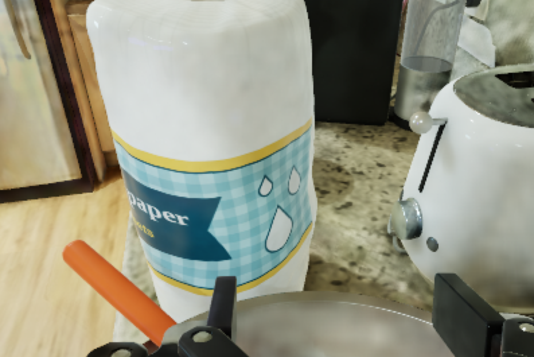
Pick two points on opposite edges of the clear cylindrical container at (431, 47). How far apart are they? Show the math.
Real size ~ 8.0 cm
Edges: (403, 42), (455, 52)
Size in pixels = sqrt((455 - 403)**2 + (52 - 42)**2) = 53 px
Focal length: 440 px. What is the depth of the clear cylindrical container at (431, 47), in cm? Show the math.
Depth = focal length * real size / size in pixels = 440 * 8.0 / 53 = 66.4 cm
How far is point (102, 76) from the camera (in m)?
0.279
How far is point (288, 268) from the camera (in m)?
0.365
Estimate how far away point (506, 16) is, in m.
0.700
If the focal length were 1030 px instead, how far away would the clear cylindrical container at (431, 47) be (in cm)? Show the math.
Depth = focal length * real size / size in pixels = 1030 * 8.0 / 53 = 155.5 cm
